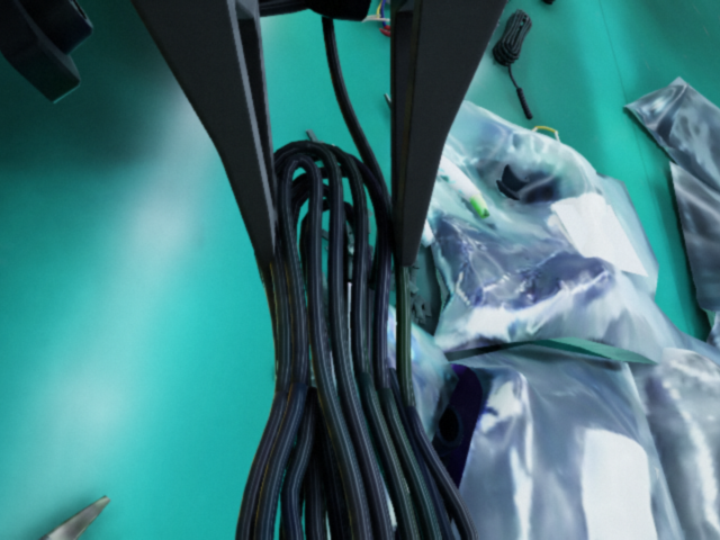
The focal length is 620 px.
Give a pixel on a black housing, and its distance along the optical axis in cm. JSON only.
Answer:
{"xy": [39, 30], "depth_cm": 18.6}

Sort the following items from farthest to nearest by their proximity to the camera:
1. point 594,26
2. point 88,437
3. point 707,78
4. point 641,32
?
point 707,78 > point 641,32 > point 594,26 > point 88,437

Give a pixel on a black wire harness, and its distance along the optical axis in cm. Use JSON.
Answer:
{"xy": [329, 450], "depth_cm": 12.5}

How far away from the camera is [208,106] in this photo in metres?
0.121

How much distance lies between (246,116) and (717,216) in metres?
0.776

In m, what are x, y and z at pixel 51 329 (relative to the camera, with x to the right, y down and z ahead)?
(-0.134, 0.026, 0.268)

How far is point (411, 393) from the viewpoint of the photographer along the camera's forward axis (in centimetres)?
13.8

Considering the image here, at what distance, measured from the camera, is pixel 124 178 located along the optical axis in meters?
0.326

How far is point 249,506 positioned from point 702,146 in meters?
1.014

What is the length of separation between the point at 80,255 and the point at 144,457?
3.89 inches

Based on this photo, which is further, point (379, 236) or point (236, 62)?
point (379, 236)

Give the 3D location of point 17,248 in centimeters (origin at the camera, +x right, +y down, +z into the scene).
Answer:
(-15.3, -1.0, 27.6)

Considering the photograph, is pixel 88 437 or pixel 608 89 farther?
pixel 608 89

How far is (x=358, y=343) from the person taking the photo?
13.5 centimetres

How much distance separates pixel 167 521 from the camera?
26.0cm

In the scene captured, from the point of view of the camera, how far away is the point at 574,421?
1.121ft

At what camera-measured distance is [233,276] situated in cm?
33.8

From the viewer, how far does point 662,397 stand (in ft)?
1.572

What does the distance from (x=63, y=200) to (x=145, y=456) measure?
129mm
